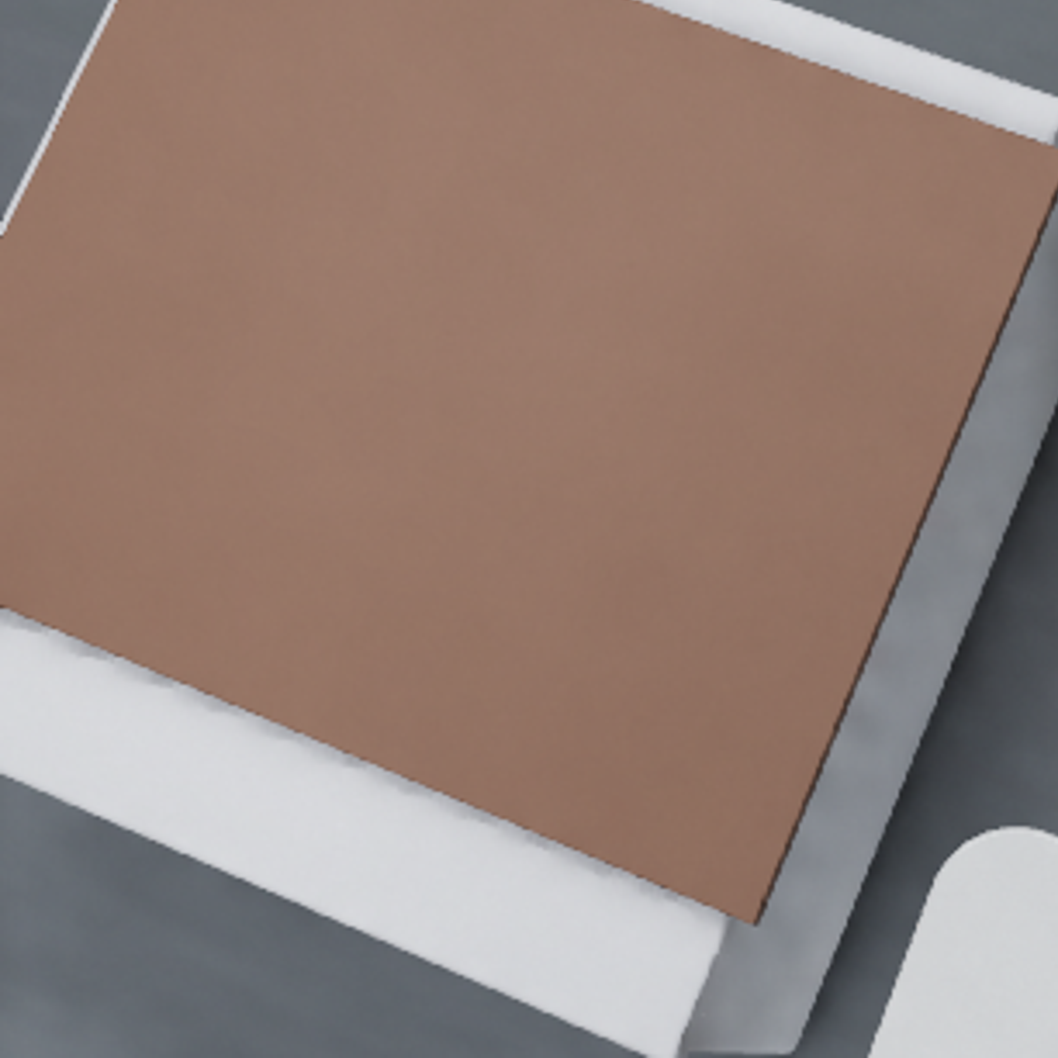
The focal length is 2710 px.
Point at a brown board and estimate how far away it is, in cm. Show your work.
Location: (354, 406)
Edges: (31, 176), (916, 540)
Span in pixels = √((916 − 31)² + (540 − 176)²) = 957 px
Actual span ≈ 58.5 cm
Depth = focal length × actual span / span in pixels = 2710 × 58.5 / 957 = 165.7 cm
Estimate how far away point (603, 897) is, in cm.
151.3
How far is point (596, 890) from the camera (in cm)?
151.5
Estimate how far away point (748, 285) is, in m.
1.569
